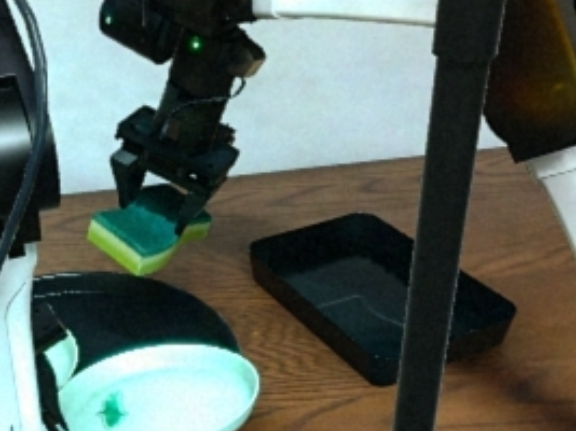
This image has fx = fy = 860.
Q: Estimate the camera's range to the pale green plate located at (216, 395). [inches] A rough figure will do.
A: Approximately 30 inches
Q: Depth reading at the green sponge located at (154, 207)? [inches] A rough figure will do.
A: Approximately 33 inches
Q: What's the range from the camera to the spot at (303, 341)? [inches] A rough figure will do.
A: Approximately 37 inches
Q: What's the depth of the spot at (249, 119) in this frame? [inches] A rough figure will do.
A: Approximately 51 inches
